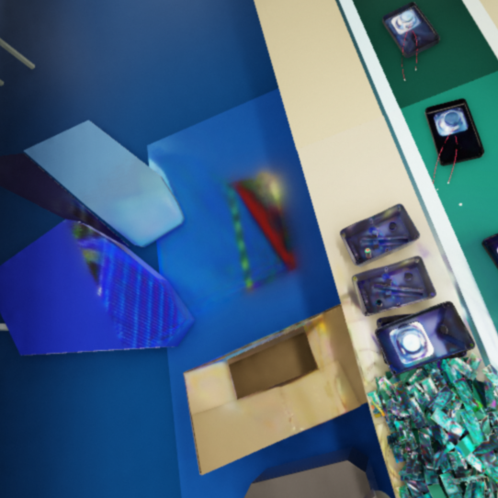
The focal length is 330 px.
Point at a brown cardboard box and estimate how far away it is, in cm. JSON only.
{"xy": [311, 358], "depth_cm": 185.3}
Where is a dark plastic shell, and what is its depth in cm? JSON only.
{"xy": [376, 296], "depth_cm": 113.0}
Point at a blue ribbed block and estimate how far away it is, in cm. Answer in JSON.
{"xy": [149, 320], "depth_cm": 209.5}
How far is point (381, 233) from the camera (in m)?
1.18
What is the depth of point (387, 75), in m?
1.36
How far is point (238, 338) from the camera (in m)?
2.02
